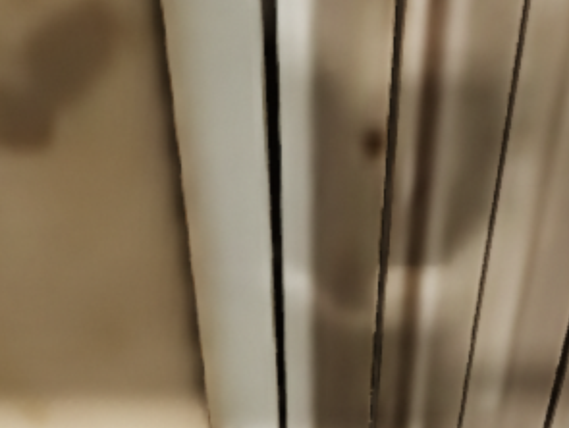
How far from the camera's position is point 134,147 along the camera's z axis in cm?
15.2

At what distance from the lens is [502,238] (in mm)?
149

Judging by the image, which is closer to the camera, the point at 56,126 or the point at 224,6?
the point at 224,6

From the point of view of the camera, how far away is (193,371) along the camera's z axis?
181 mm

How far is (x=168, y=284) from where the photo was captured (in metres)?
0.17

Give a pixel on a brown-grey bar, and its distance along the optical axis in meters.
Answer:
(552,174), 0.141 meters

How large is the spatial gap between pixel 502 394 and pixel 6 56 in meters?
0.14

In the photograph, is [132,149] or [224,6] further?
[132,149]

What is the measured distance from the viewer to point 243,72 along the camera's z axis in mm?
134

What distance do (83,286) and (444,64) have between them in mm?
101

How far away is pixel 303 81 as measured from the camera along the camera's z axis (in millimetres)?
134

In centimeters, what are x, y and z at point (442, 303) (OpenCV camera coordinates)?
(3.7, 2.1, 15.7)

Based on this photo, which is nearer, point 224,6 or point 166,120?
point 224,6

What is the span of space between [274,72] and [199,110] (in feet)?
0.06

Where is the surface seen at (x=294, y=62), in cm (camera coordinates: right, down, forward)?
(0.2, -2.9, 13.3)

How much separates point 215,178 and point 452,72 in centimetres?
5.3

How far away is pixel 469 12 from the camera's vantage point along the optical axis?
127mm

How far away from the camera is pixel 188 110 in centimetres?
13.8
